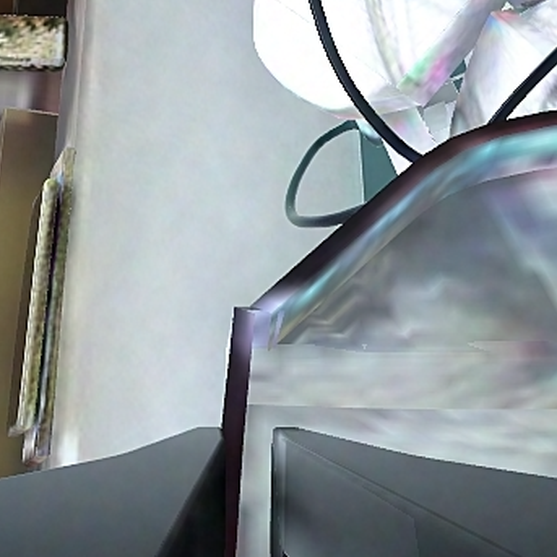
Which is closer to the camera if you compare the spot at 233,263 and the spot at 388,31?
=> The spot at 388,31 is the nearer one.
Let me know the depth of the thin rectangular slab seen at 30,358. A rough figure will do.
=> It's about 0.55 m away.
Is the spot at 202,229 further away from the camera than the spot at 388,442?
=> Yep.
